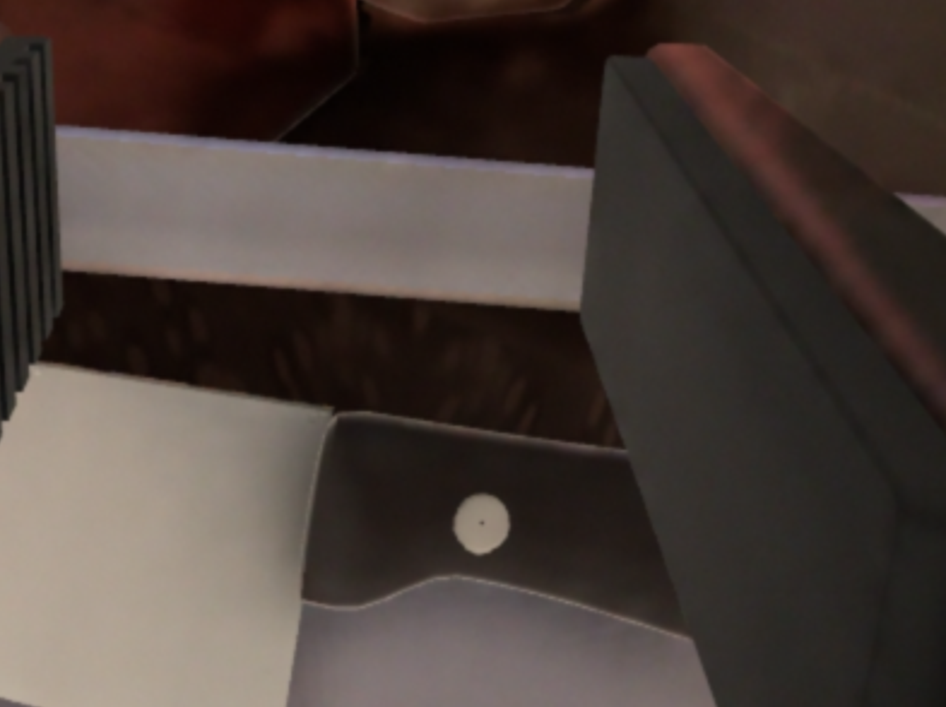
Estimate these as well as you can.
(1) I'm teleoperating. How do I nudge the gripper in its own frame to get to pixel (581,429)?
A. left by 4.6 centimetres, down by 9.8 centimetres, forward by 15.2 centimetres
B. right by 4.6 centimetres, up by 9.8 centimetres, forward by 15.2 centimetres
C. right by 4.6 centimetres, down by 9.8 centimetres, forward by 15.2 centimetres
D. left by 4.6 centimetres, up by 9.8 centimetres, forward by 15.2 centimetres
Solution: C.
(2) What's the z-distance of pixel (381,22) from the camera?
A. 35.7 centimetres
B. 72.7 centimetres
C. 17.5 centimetres
D. 148.2 centimetres
Solution: A.
(3) How far does pixel (381,22) sit to either side of the jaws? (in cm)
Solution: Right by 0.8 centimetres
